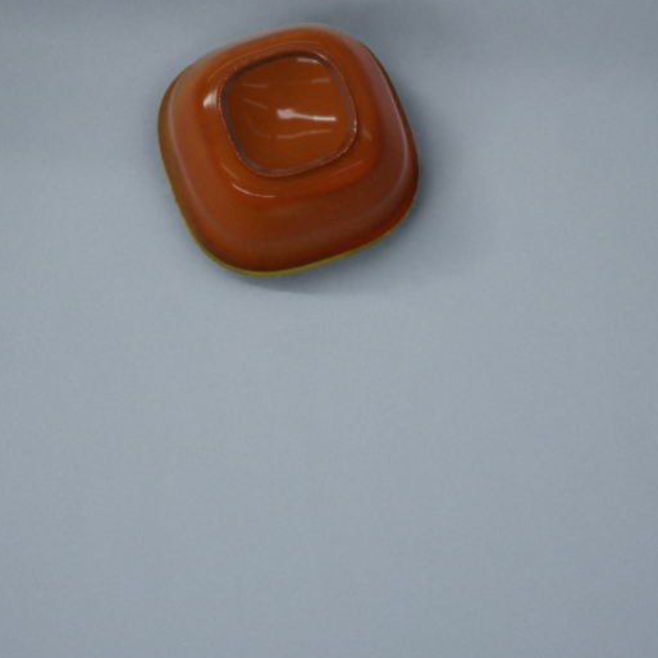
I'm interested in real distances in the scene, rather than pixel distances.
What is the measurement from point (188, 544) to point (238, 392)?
0.06m

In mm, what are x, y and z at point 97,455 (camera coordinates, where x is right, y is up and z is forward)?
(-88, -48, 1015)

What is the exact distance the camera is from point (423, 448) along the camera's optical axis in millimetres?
1018

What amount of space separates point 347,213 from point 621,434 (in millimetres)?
135

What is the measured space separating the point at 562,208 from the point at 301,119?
0.12 m

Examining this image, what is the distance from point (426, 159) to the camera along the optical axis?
1051 millimetres

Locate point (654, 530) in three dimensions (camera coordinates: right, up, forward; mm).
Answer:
(124, -77, 1010)

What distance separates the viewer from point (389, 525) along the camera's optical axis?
3.310ft

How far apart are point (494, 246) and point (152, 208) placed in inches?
5.32

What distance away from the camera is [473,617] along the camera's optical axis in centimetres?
99.9

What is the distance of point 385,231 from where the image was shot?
1033 mm

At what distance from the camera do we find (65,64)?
41.75 inches

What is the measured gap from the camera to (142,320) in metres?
1.03

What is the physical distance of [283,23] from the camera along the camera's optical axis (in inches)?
42.00

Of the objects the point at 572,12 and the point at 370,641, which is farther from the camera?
the point at 572,12

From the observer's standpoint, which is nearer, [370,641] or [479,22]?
[370,641]
